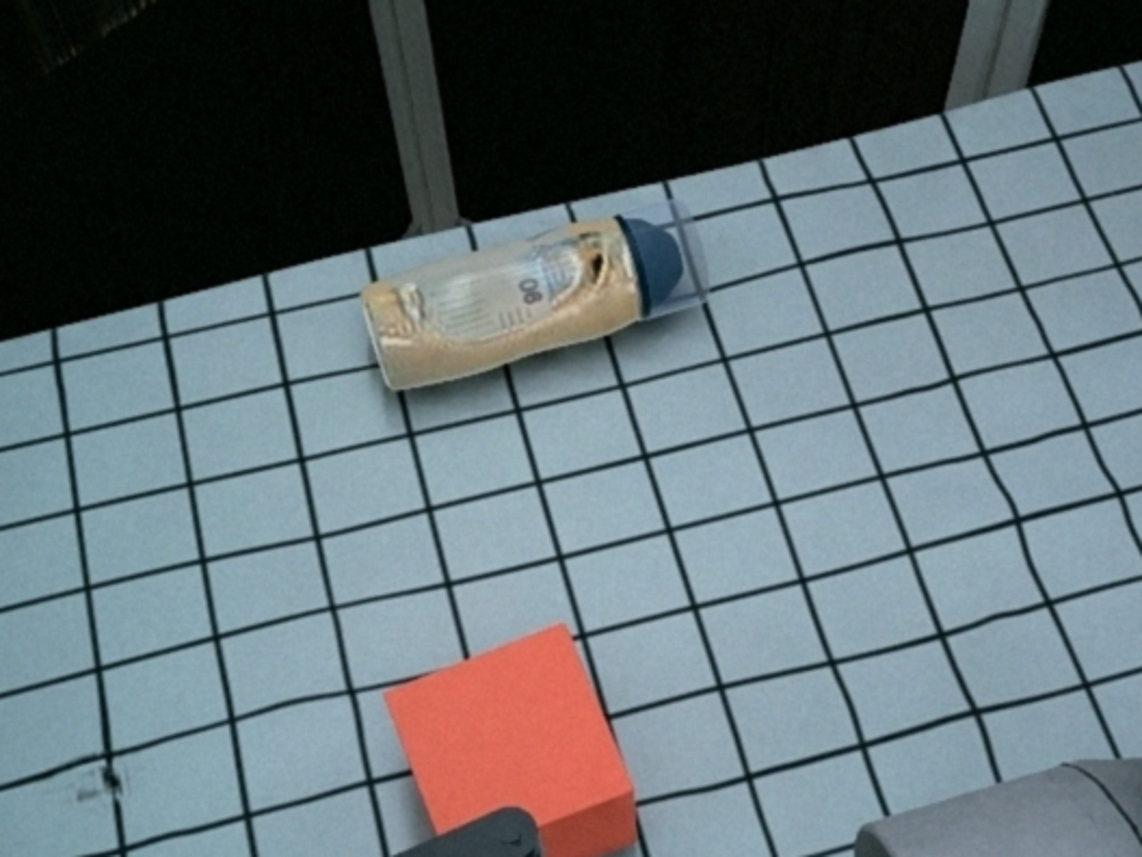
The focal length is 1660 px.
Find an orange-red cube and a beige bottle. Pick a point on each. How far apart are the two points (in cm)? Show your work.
Orange-red cube: at (524, 704), depth ~ 57.4 cm
Beige bottle: at (453, 310), depth ~ 67.5 cm
Difference across the image ~ 15.1 cm
Depth difference = 67.5 - 57.4 = 10.1 cm
Distance = sqrt(difference across the image**2 + depth difference**2) = sqrt(15.1**2 + 10.1**2) = 18.2 cm
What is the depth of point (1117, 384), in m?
0.723
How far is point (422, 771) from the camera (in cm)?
56.2
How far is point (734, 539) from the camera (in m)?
0.683
